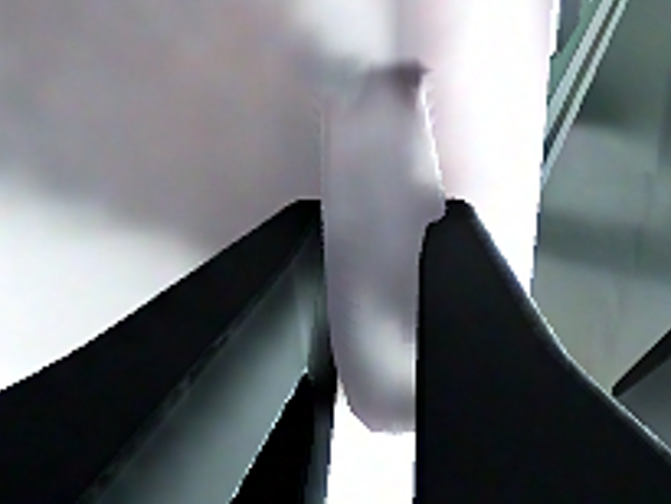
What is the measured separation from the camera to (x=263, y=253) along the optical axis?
6.6cm

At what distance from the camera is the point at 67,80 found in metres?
0.09

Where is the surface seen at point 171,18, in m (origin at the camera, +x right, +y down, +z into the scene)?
(-0.013, -0.019, 0.078)

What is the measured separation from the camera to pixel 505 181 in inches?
3.19

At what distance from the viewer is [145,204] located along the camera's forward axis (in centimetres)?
9.2

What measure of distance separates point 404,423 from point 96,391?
3.9cm

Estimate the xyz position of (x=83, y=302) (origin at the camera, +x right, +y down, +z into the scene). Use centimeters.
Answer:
(-2.5, 0.5, 10.3)

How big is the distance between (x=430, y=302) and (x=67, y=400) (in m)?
0.02

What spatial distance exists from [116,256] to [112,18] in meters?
0.03

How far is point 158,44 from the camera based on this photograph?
0.08 m

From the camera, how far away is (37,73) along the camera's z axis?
86mm

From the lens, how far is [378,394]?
76 mm

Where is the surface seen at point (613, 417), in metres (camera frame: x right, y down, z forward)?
(0.012, 0.007, 0.040)

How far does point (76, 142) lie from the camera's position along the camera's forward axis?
0.295ft

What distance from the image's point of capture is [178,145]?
3.39 inches
